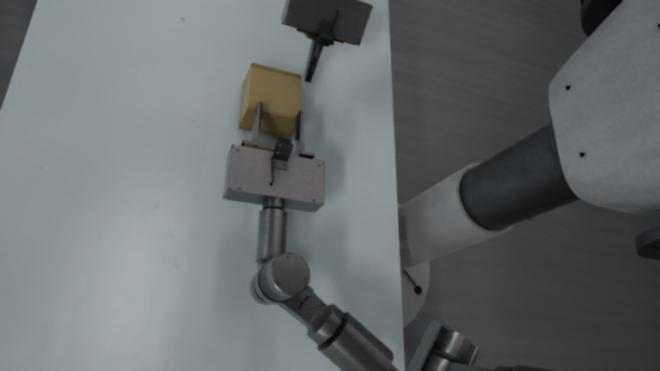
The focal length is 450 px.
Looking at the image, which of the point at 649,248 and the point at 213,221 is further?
the point at 213,221

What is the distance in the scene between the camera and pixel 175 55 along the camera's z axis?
91.1 cm

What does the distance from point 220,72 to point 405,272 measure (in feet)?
2.947

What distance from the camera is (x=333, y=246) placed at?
895mm

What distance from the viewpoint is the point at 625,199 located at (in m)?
0.588

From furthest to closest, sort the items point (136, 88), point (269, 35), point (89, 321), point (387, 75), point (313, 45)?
point (387, 75) > point (269, 35) > point (313, 45) > point (136, 88) > point (89, 321)

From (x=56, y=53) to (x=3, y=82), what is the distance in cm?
91.2

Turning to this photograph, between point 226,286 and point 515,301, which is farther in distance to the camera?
point 515,301

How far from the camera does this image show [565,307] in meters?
2.087

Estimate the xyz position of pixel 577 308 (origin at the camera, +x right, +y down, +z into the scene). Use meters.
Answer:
(1.157, 0.575, 2.114)

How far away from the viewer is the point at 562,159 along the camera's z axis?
66.5cm

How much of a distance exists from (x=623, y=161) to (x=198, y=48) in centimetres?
78.0

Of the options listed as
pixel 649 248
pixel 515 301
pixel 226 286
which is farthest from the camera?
pixel 515 301

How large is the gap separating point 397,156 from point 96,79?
1402mm

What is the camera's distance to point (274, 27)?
103.2 cm

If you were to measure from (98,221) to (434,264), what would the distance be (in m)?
1.439

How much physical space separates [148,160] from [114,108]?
0.378ft

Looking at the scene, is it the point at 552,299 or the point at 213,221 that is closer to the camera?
the point at 213,221

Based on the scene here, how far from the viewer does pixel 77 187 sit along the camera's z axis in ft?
2.480

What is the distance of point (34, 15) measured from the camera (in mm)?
831

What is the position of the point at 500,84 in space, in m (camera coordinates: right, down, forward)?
(0.930, -0.551, 2.472)

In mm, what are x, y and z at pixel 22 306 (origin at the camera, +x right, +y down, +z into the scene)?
(-454, 179, 670)

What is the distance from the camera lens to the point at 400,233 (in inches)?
43.82
